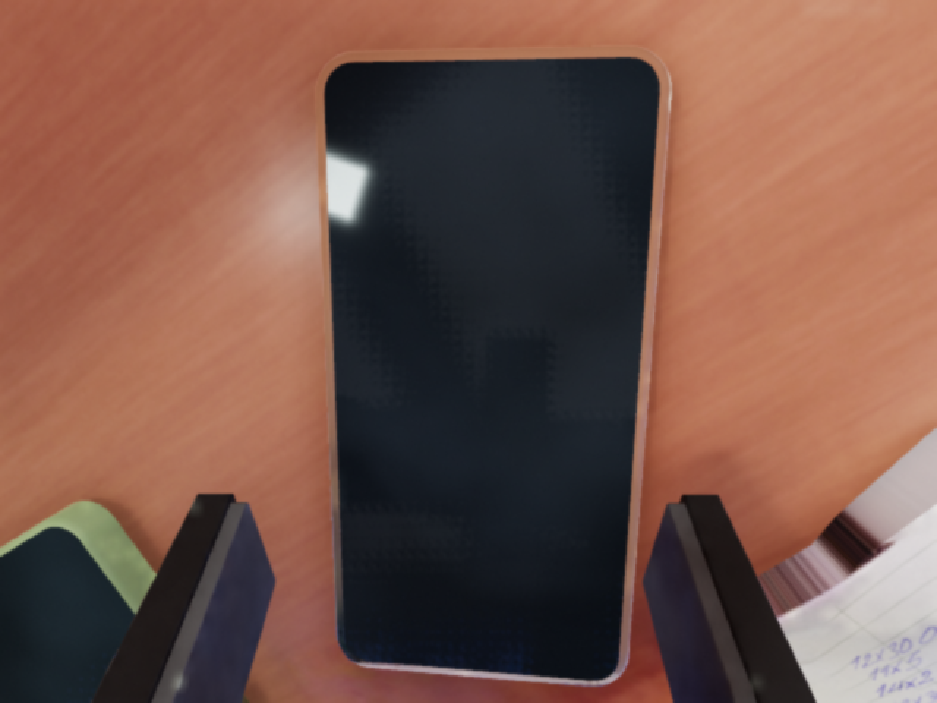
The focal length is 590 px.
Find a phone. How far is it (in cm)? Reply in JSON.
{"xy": [447, 533], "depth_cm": 14.3}
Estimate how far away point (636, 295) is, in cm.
12.7
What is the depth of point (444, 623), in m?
0.148
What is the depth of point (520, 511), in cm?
14.0
